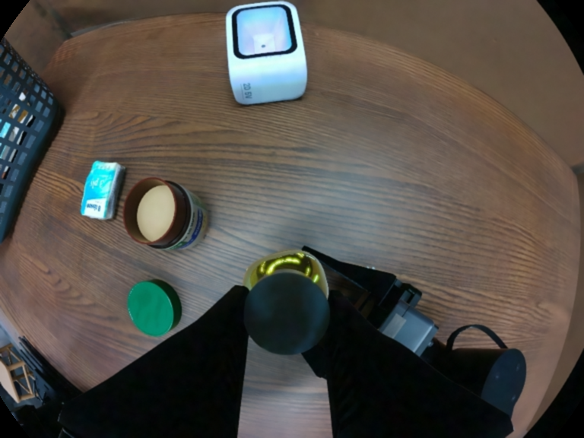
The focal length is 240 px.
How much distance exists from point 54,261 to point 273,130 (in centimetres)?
41.4

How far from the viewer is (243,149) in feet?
0.89

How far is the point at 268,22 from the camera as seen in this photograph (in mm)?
227

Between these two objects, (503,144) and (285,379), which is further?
(503,144)

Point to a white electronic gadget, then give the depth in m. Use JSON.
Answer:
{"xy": [271, 39], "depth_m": 0.247}

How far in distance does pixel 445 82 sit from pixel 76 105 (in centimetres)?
68.6

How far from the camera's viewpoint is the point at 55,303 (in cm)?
23.4

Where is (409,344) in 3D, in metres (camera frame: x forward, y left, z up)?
(0.094, -0.058, -0.061)

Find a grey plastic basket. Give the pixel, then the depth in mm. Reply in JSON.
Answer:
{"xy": [42, 132], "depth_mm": 232}

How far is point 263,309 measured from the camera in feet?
0.26

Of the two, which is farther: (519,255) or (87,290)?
(519,255)

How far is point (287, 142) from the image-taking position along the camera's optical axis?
0.27 meters

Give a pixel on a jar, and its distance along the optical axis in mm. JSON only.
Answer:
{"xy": [160, 201], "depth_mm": 200}

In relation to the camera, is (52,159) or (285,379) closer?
(285,379)

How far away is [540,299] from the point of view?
257 millimetres

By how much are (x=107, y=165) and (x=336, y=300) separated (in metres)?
0.32

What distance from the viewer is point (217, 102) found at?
280 mm

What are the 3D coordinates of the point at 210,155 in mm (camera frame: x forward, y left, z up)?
(270, 100, 78)

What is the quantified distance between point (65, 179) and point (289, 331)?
436 mm

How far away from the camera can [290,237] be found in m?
0.26
